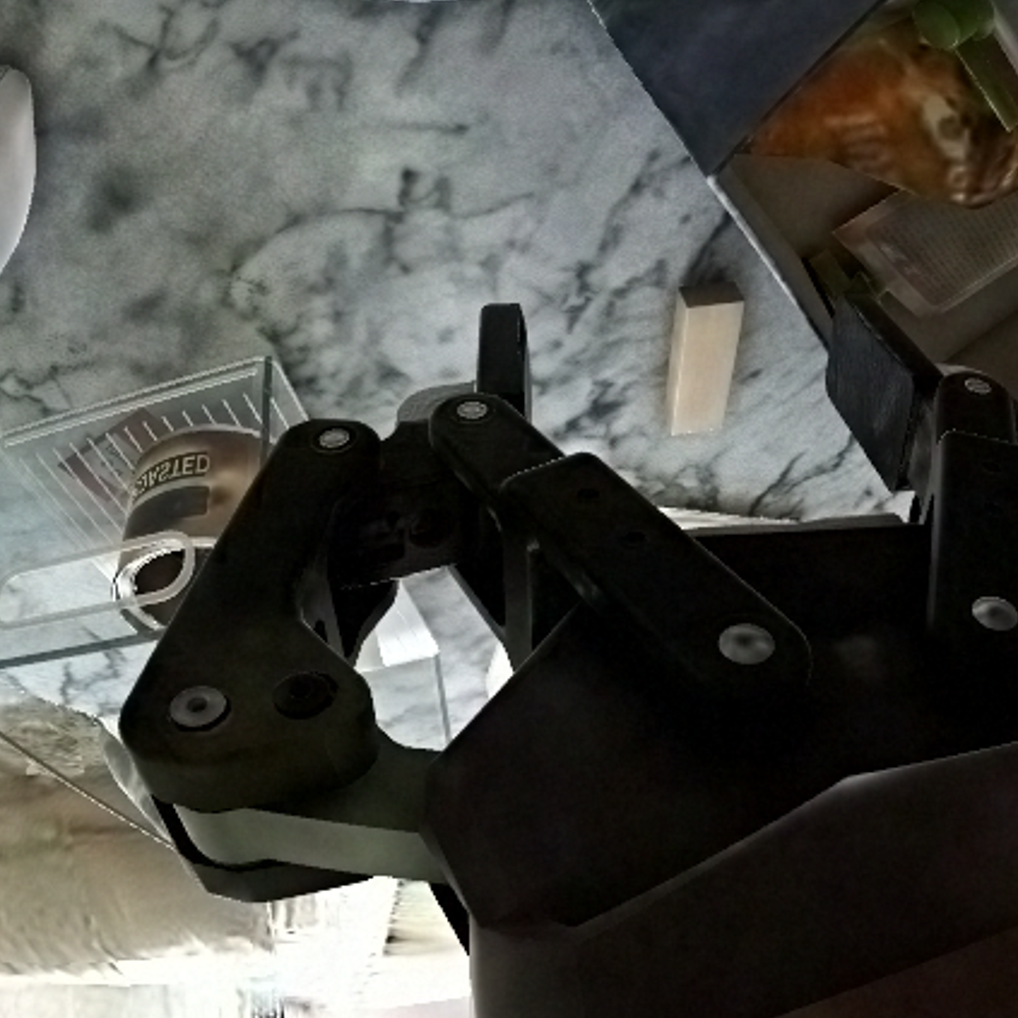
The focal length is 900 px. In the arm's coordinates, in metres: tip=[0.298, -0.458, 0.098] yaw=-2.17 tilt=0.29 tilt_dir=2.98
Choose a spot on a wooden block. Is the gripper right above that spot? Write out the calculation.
Wooden block: pixel (689, 376)
Going straight down, the gripper lands at: (536, 38)
Error right in the image ≈ 0.063 m
Error up in the image ≈ -0.149 m
Image right, in the arm's axes = (cos(yaw), sin(yaw)) = (cos(-2.17), sin(-2.17)) = (-0.564, -0.826)
Image up, in the arm's axes = (-sin(yaw), cos(yaw)) = (0.826, -0.564)
Move = error right × image right + error up × image up = 0.063 × (-0.564, -0.826) + (-0.149) × (0.826, -0.564) = (-0.159, 0.032) m
New position = tip + move = (0.298, -0.458) + (-0.159, 0.032) = (0.139, -0.426) m
Length of the move = √((-0.159)² + 0.032²) = 0.162 m
Lined up (within 0.02 m)? 0.162 ≥ 0.02, so no
